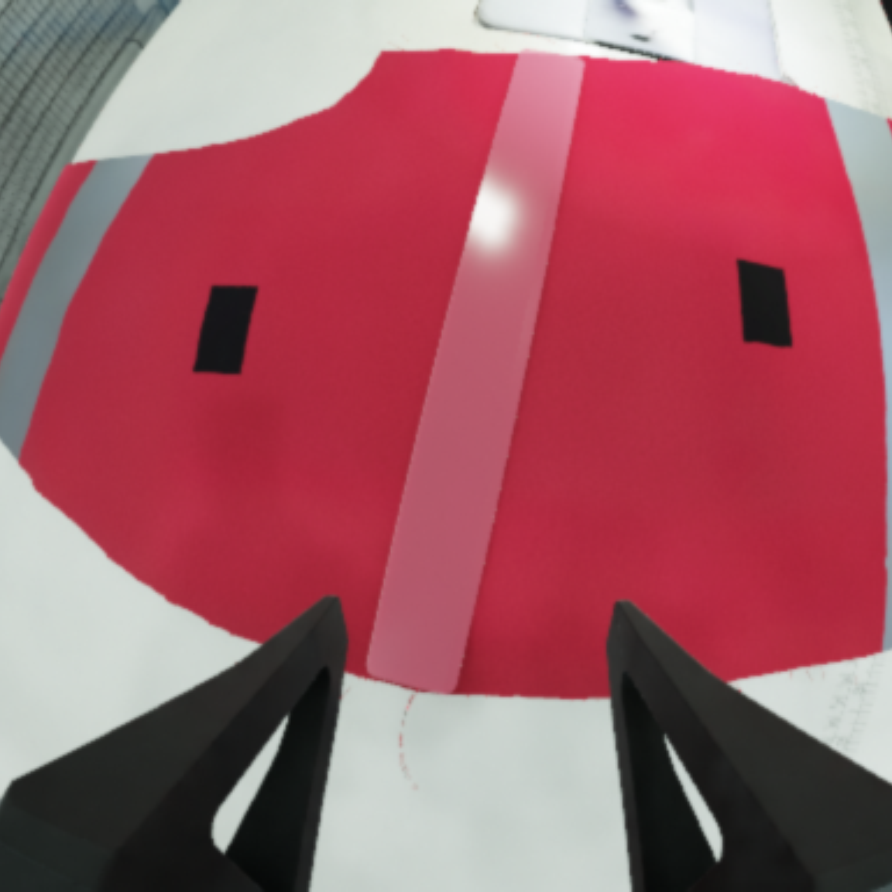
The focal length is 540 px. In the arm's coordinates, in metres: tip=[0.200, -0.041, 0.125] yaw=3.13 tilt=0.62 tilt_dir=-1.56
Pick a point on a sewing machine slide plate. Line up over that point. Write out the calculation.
Sewing machine slide plate: pixel (632, 36)
Where the gripper would land: (487, 581)
Gap right in the image ≈ 0.081 m
Gap up in the image ≈ 0.281 m
Image right, in the arm's axes = (cos(yaw), sin(yaw)) = (cos(3.13), sin(3.13)) = (-1.000, 0.012)
Image up, in the arm's axes = (-sin(yaw), cos(yaw)) = (-0.012, -1.000)
Move = gap right × image right + gap up × image up = 0.081 × (-1.000, 0.012) + 0.281 × (-0.012, -1.000) = (-0.084, -0.280) m
Target = tip + move = (0.200, -0.041) + (-0.084, -0.280) = (0.116, -0.321) m
Length of the move = √((-0.084)² + (-0.280)²) = 0.292 m
Lined up already (within 0.02 m)? 0.292 ≥ 0.02, so no
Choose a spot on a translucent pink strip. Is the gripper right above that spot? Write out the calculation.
Translucent pink strip: pixel (416, 598)
Where the gripper would land: (487, 581)
Gap right in the image ≈ -0.026 m
Gap up in the image ≈ -0.006 m
Image right, in the arm's axes = (cos(yaw), sin(yaw)) = (cos(3.13), sin(3.13)) = (-1.000, 0.012)
Image up, in the arm's axes = (-sin(yaw), cos(yaw)) = (-0.012, -1.000)
Move = gap right × image right + gap up × image up = -0.026 × (-1.000, 0.012) + (-0.006) × (-0.012, -1.000) = (0.026, 0.006) m
Target = tip + move = (0.200, -0.041) + (0.026, 0.006) = (0.226, -0.035) m
Length of the move = √(0.026² + 0.006²) = 0.027 m
Lined up (within 0.02 m)? 0.027 ≥ 0.02, so no
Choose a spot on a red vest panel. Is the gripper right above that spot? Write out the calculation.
Red vest panel: pixel (774, 228)
Where the gripper would land: (487, 581)
Gap right in the image ≈ 0.133 m
Gap up in the image ≈ 0.153 m
Image right, in the arm's axes = (cos(yaw), sin(yaw)) = (cos(3.13), sin(3.13)) = (-1.000, 0.012)
Image up, in the arm's axes = (-sin(yaw), cos(yaw)) = (-0.012, -1.000)
Move = gap right × image right + gap up × image up = 0.133 × (-1.000, 0.012) + 0.153 × (-0.012, -1.000) = (-0.135, -0.151) m
Target = tip + move = (0.200, -0.041) + (-0.135, -0.151) = (0.065, -0.192) m
Length of the move = √((-0.135)² + (-0.151)²) = 0.203 m
Lined up (within 0.02 m)? 0.203 ≥ 0.02, so no
